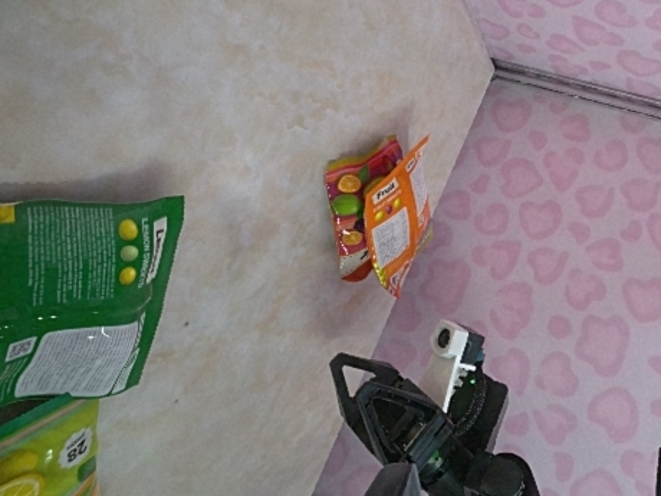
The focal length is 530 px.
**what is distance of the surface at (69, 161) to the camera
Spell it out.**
thirty-nine centimetres

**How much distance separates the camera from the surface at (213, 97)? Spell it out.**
forty-four centimetres

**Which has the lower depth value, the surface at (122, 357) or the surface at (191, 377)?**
the surface at (122, 357)

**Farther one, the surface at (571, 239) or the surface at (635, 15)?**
the surface at (571, 239)

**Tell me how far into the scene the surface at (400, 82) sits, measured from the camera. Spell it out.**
sixty-two centimetres

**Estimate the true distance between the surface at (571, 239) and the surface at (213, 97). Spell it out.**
fifty-eight centimetres

